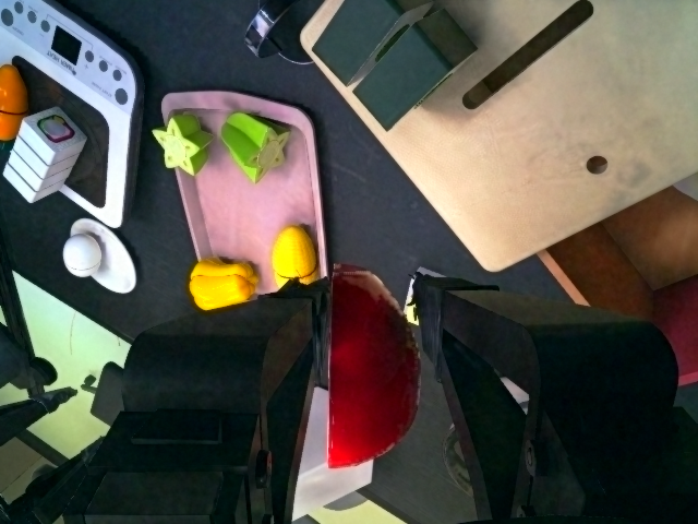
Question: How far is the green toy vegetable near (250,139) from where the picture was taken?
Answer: 395 mm

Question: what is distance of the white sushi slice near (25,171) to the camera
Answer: 483 mm

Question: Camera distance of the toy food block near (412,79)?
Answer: 194 mm

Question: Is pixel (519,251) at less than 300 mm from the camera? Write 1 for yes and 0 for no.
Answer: 1

